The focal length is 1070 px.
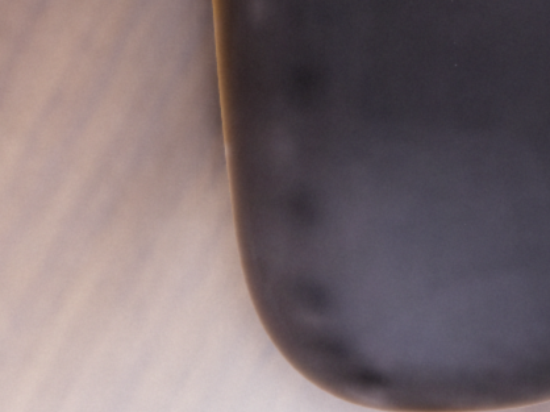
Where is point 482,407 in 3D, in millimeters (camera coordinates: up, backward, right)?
(-30, -155, 30)

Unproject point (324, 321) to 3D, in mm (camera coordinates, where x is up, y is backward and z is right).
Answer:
(-17, -154, 7)

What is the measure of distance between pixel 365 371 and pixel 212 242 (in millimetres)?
42

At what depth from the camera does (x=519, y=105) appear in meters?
0.145

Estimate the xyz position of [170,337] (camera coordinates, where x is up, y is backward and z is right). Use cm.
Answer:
(-2.2, -18.2, -1.8)

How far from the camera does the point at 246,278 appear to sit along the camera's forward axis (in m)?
0.164

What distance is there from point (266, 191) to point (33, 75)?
0.054 metres

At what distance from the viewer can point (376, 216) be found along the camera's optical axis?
0.489 ft

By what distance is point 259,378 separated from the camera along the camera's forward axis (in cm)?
18.2

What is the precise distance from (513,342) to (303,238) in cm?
3.3

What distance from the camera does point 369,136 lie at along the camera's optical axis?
14.9 centimetres

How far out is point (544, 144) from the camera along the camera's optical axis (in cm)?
14.4

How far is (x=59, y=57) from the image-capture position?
0.610 ft

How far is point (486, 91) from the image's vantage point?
14.5cm

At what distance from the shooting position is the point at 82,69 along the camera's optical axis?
0.609 ft

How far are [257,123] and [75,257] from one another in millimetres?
47

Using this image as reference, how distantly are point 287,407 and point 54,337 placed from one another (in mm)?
41
